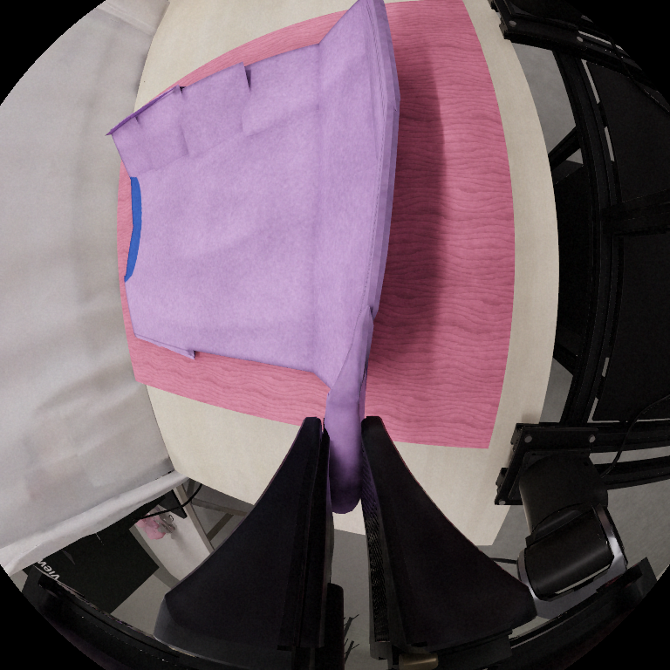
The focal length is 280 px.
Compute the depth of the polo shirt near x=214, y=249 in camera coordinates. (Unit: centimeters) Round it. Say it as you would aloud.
twenty-four centimetres
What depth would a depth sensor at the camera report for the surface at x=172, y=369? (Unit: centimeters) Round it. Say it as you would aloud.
thirty-one centimetres
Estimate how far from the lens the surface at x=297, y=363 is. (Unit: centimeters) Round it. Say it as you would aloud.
twenty-four centimetres
